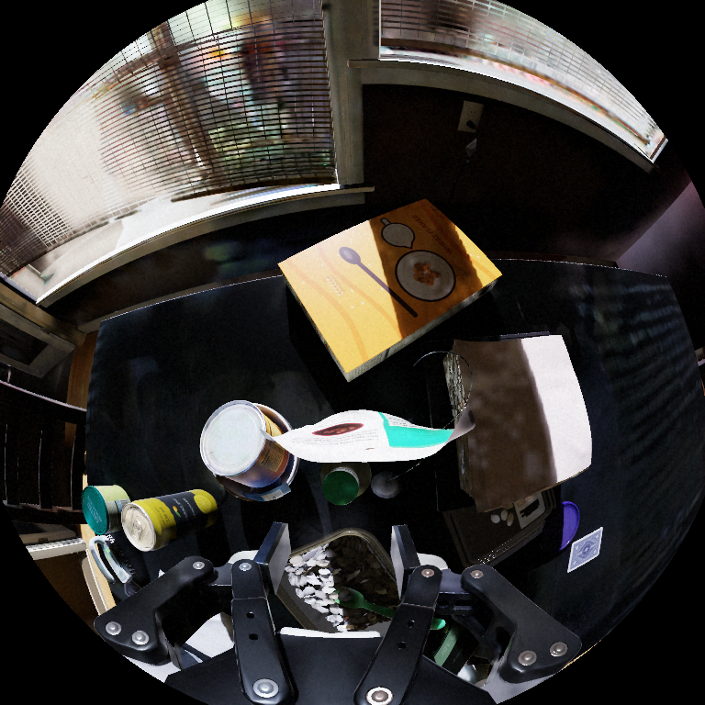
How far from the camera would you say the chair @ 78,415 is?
roughly 469 mm
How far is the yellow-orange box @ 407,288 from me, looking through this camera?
roughly 343 mm
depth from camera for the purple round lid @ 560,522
roughly 256 mm
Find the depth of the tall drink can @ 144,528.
roughly 162 mm
